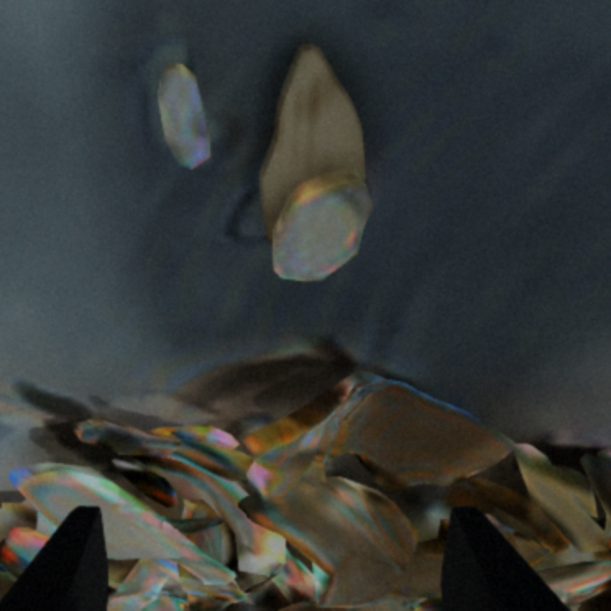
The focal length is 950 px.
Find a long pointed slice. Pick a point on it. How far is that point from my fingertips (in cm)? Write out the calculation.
Where the fingertips would meet: at (275, 541), depth ≈ 11.8 cm
Long pointed slice: at (311, 94), depth ≈ 13.8 cm
Ahead = object depth - fingertip depth = 13.8 - 11.8 = 2.0 cm
Right of the fingertips ≈ 0.6 cm
Down from the fingertips ≈ -6.0 cm
Straight-line distance = sqrt(ahead^2 + right^2 + down^2) = sqrt(2.0^2 + 0.6^2 + (-6.0)^2) = 6.4 cm
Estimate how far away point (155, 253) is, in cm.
16.0
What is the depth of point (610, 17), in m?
0.136
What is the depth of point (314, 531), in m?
0.182
